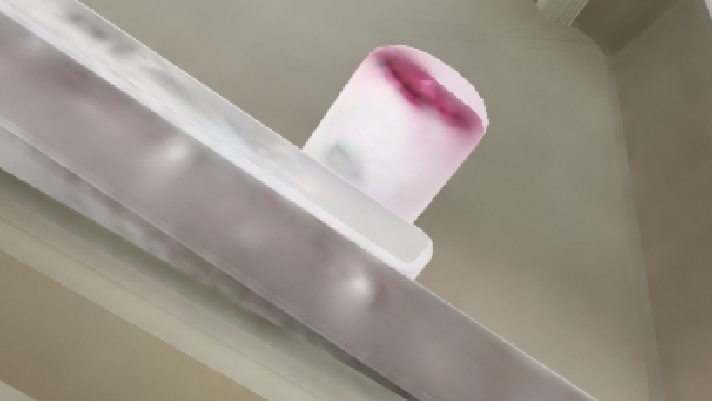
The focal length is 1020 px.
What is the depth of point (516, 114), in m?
0.340
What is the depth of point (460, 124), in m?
0.180
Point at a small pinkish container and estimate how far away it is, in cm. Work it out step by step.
Location: (394, 157)
Edge pixels: (360, 189), (446, 64)
Apparent size = √((446 − 360)² + (189 − 64)²) = 152 px
True size ≈ 2.9 cm
Distance = focal length × true size / apparent size = 1020 × 2.9 / 152 = 19.5 cm
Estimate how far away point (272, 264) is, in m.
0.156
